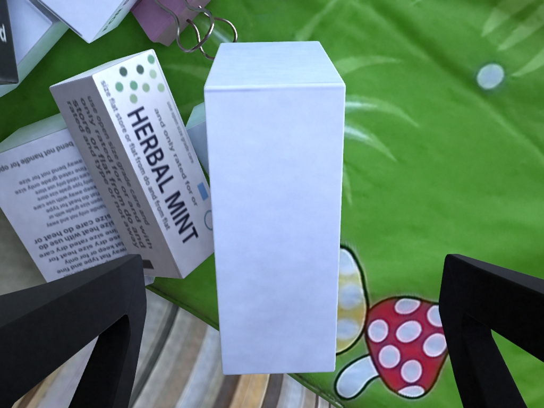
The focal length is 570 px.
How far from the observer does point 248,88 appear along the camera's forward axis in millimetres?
133

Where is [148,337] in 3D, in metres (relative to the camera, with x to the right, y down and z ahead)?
(-0.054, 0.058, 0.251)

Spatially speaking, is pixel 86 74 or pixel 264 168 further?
pixel 86 74

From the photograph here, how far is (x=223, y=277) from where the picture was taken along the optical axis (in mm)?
154

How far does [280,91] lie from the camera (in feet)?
0.437

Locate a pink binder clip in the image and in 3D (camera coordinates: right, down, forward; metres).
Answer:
[157, 25], at (-0.041, -0.065, 0.208)

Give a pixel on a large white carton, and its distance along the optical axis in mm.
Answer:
[279,258], 152 mm

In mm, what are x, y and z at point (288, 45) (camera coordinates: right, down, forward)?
(5, -50, 182)

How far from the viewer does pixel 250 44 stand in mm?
185

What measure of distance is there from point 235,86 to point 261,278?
5.2 cm

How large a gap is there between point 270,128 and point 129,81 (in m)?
0.067

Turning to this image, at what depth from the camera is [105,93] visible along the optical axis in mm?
175

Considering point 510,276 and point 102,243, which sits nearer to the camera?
point 510,276

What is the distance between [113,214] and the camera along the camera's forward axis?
0.202m

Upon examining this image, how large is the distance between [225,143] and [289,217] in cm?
2.5

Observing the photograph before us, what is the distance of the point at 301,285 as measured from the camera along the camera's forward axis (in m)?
0.155

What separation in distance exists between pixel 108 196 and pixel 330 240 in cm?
8.8

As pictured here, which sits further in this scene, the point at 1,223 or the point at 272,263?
the point at 1,223

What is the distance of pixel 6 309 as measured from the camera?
7.3 cm
